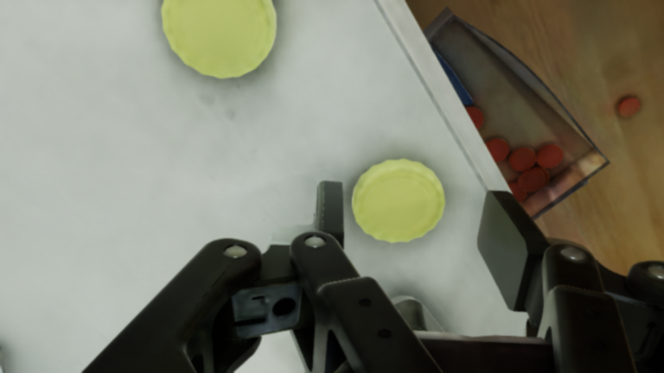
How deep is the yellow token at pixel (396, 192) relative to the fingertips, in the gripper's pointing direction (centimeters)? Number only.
0.7
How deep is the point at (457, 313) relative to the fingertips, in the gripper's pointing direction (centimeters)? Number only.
2.2
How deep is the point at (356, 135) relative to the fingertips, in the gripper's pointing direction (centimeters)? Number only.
1.0
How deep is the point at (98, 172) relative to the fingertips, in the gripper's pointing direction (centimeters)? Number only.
1.3
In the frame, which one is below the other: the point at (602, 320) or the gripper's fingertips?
the point at (602, 320)
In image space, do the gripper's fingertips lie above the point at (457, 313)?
yes
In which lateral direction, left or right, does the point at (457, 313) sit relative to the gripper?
right
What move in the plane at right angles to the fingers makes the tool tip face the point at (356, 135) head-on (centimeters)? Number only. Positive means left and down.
(1.8, -2.4)
